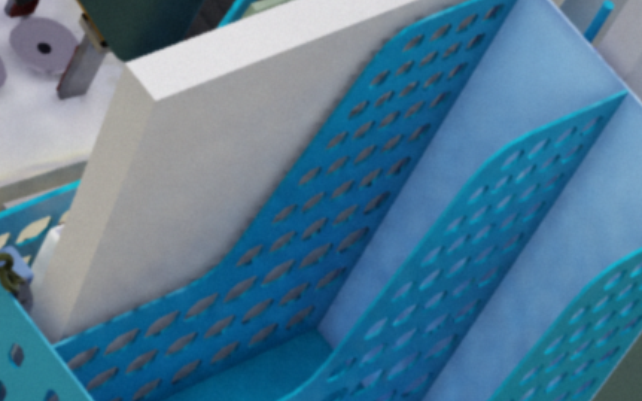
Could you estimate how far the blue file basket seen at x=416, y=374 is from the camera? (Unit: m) 1.69
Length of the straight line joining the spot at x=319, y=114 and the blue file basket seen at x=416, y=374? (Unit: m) 0.21
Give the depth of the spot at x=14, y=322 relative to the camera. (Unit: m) 1.56
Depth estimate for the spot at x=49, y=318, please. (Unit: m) 1.56
